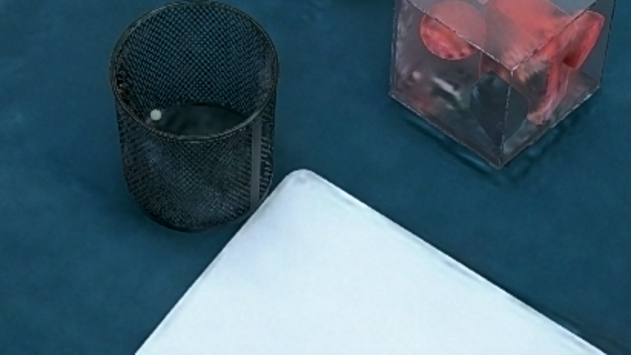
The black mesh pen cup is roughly 0.3 feet across.
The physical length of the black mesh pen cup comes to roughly 0.4 feet.
